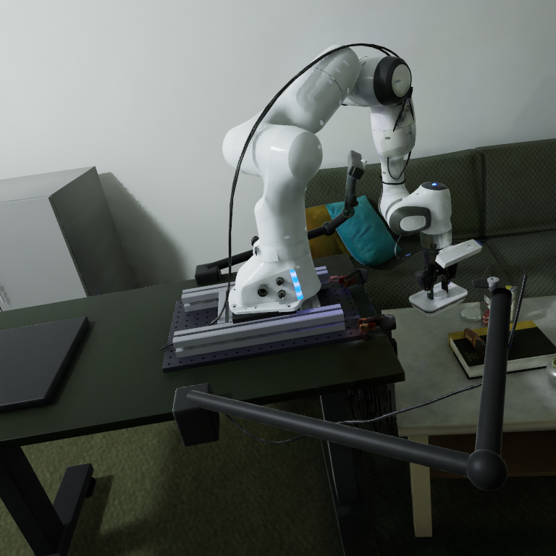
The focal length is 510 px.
Which is the more faraway one, the spot at <158, 231> or the white lid at <441, 295>?
the spot at <158, 231>
Is the spot at <84, 247> or the spot at <386, 549> the nearer one?
the spot at <386, 549>
Distance from camera to the spot at <292, 494> minus distance to the spot at <512, 551>: what is it?
roughly 28 cm
How far back from the lens is the spot at <416, 302>?
roughly 152 cm
Find out if the spot at <434, 19> is farther than 100 cm from the camera
Write 1 for yes and 0 for no.
1
How far is the spot at <84, 247> located from the white lid at <441, 295>?
roughly 158 cm
